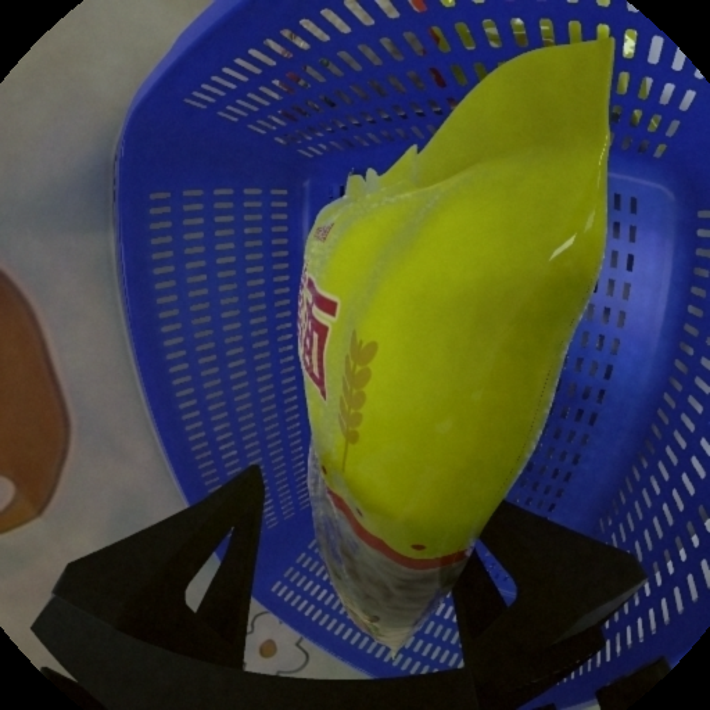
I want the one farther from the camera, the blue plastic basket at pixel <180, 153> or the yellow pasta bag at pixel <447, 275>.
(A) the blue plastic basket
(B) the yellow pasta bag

(A) the blue plastic basket

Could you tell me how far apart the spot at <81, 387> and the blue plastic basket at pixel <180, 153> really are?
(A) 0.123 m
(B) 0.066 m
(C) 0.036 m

(A) 0.123 m

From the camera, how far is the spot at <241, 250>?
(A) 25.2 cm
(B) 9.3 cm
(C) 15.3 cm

(C) 15.3 cm

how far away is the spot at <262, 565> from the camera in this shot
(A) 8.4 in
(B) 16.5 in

(A) 8.4 in

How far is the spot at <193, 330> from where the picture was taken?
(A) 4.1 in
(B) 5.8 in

(B) 5.8 in

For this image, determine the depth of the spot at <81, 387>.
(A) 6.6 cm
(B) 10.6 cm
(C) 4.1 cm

(B) 10.6 cm

